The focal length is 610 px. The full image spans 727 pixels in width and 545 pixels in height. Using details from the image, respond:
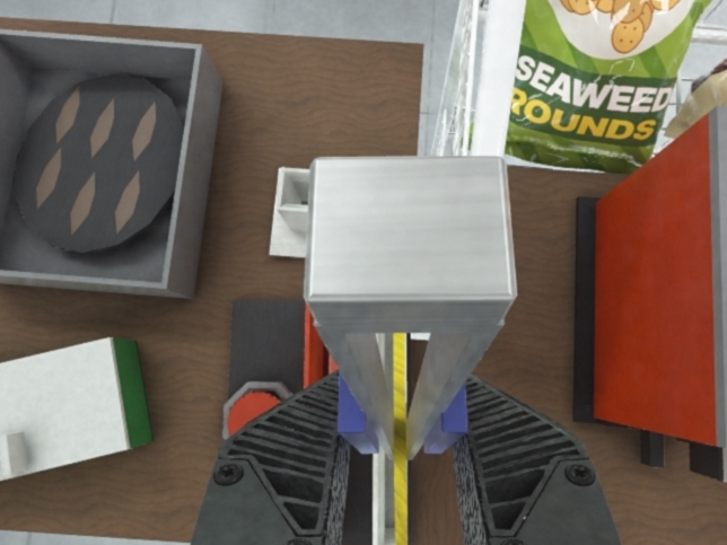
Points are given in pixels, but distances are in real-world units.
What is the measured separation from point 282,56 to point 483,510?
0.46m

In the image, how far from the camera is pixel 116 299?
48.1 centimetres

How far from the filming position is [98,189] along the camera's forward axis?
47.4 cm

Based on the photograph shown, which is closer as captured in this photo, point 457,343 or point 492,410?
point 457,343

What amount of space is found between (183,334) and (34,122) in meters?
0.21

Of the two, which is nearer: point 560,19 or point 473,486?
point 473,486

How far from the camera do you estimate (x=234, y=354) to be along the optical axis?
0.47 m

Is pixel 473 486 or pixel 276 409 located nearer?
pixel 473 486

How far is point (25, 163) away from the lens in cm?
48.7

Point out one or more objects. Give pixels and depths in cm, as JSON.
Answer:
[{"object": "green white box", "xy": [50, 401], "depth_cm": 42.3}, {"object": "yellow disc", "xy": [401, 346], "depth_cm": 26.5}, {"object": "snack rack", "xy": [506, 15], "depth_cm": 28.0}, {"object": "dark grey round disc", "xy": [97, 165], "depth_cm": 47.9}]

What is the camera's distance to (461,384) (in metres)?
0.10

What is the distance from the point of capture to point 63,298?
483 mm

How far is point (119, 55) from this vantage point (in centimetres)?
47.1

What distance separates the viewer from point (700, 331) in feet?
0.97

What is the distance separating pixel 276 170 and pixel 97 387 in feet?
0.67

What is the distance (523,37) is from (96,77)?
340mm

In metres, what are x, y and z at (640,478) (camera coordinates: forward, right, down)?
(0.444, 0.203, 0.152)

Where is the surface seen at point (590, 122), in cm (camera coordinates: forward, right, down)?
(44.0, 16.6, -11.0)
